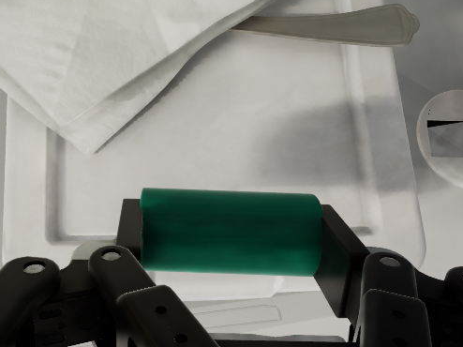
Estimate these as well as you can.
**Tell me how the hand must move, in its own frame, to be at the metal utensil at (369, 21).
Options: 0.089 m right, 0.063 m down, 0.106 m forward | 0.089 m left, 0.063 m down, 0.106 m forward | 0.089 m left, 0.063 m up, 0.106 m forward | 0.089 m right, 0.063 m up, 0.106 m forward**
0.089 m right, 0.063 m up, 0.106 m forward

